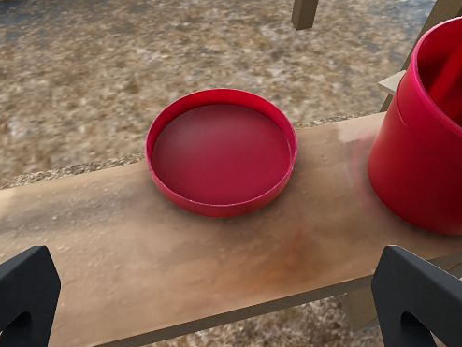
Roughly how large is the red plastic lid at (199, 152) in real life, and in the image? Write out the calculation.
Physical size: about 12.2 cm
Endpoints: (145, 152), (296, 152)
Apparent size = 296 - 145 = 151 px
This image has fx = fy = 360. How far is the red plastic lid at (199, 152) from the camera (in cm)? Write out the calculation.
Depth = focal length * physical size / apparent size = 360 * 12.2 / 151 = 29.1 cm
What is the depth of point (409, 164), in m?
0.225
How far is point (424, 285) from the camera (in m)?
0.068
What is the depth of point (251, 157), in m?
0.294
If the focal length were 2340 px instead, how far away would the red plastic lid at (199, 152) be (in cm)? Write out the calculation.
Depth = focal length * physical size / apparent size = 2340 * 12.2 / 151 = 189.1 cm
